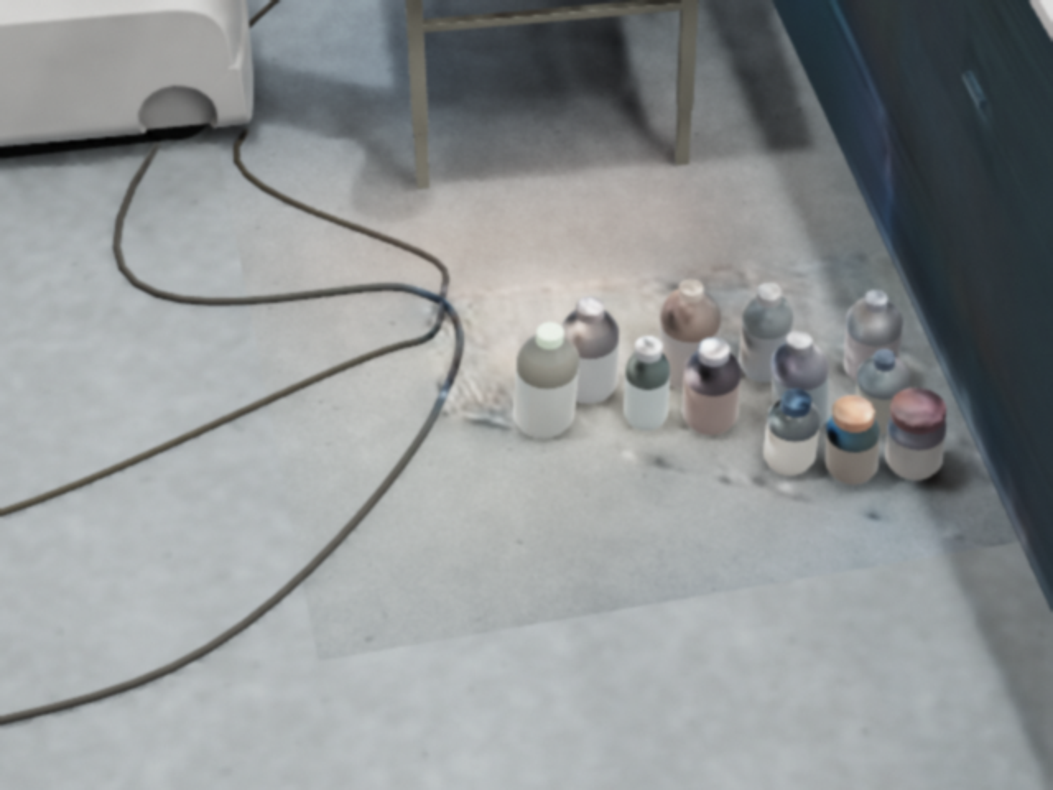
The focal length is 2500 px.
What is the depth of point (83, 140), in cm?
421.3
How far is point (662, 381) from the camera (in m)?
3.675
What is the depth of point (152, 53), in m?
4.052
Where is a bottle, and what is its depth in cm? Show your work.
Pixel: (920, 428)
Edge pixels: (912, 480), (919, 388)
Apparent size = √((919 − 912)² + (480 − 388)²) = 92 px
Physical size ≈ 14.1 cm
Distance from the camera = focal length × physical size ÷ apparent size = 2500 × 14.1 ÷ 92 = 383.2 cm
